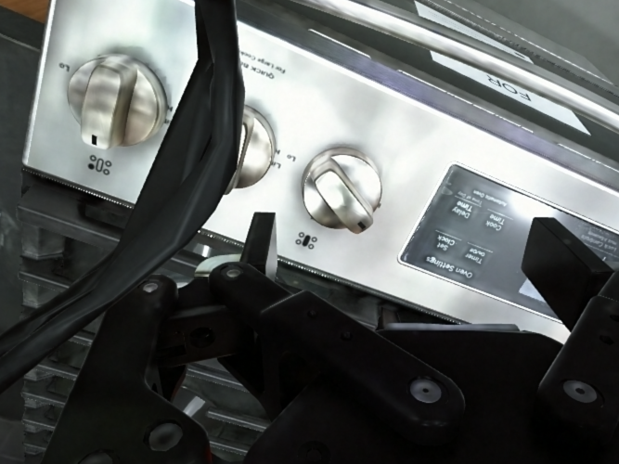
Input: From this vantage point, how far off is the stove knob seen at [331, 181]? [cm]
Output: About 26.0 cm
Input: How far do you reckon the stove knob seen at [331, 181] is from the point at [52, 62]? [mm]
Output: About 175 mm
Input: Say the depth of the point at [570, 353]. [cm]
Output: About 8.1 cm
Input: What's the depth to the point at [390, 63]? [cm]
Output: About 39.6 cm
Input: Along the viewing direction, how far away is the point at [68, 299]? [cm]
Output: About 8.1 cm
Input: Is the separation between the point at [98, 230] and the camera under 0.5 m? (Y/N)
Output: Y
